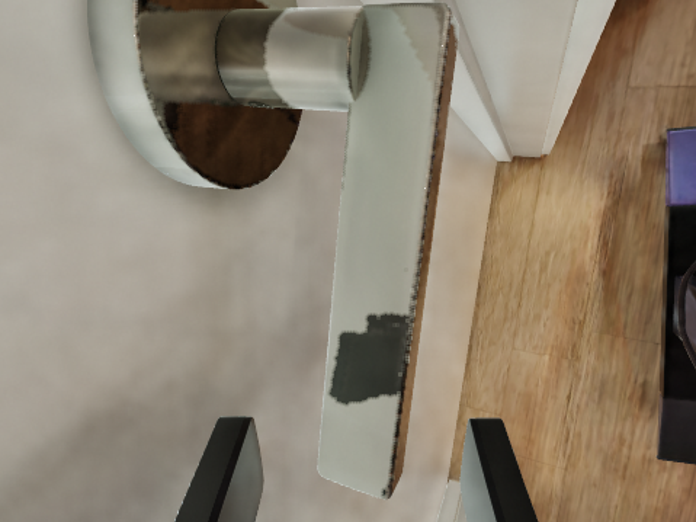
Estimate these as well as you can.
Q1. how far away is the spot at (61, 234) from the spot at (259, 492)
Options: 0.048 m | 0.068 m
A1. 0.068 m

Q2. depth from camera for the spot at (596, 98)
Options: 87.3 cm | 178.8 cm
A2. 87.3 cm

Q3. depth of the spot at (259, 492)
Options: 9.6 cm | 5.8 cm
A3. 9.6 cm

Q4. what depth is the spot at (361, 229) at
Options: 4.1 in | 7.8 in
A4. 4.1 in

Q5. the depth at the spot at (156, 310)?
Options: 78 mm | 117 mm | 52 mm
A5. 117 mm

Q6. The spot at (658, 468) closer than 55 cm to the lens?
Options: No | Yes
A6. No

